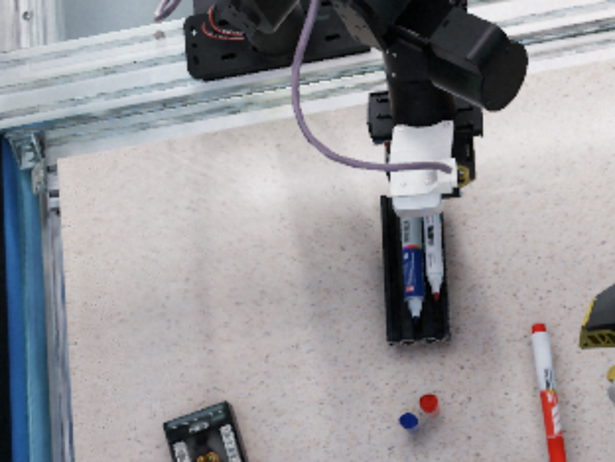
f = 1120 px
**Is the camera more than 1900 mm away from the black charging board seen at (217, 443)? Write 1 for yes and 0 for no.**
0

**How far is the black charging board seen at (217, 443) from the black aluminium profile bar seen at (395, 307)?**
about 214 mm

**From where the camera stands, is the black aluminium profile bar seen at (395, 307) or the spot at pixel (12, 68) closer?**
the black aluminium profile bar seen at (395, 307)

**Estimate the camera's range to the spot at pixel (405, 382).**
about 1058 mm

